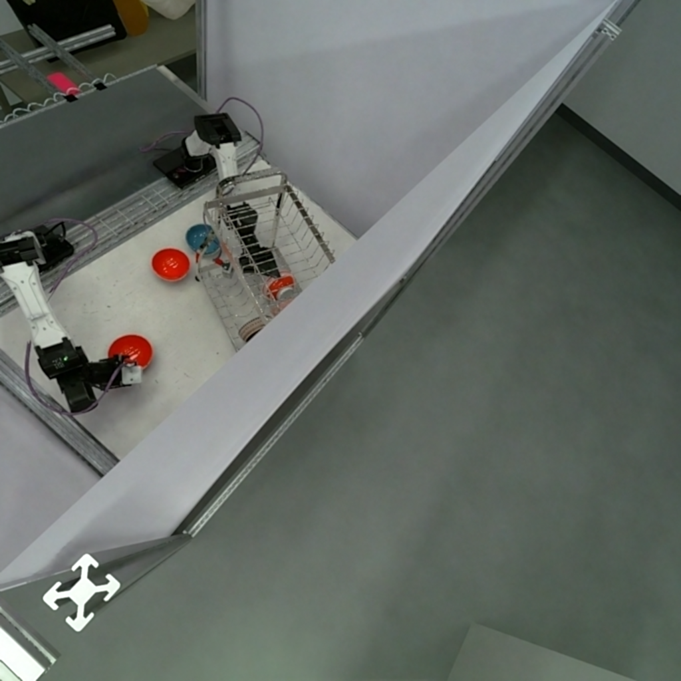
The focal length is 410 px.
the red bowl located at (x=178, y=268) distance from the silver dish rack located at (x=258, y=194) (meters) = 0.41
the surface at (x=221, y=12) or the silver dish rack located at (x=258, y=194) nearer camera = silver dish rack located at (x=258, y=194)
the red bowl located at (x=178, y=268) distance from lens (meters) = 1.34
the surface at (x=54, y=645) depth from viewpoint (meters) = 1.47
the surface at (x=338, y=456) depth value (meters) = 2.04
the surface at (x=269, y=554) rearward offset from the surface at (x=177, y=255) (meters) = 0.45
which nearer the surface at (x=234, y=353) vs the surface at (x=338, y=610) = surface at (x=234, y=353)
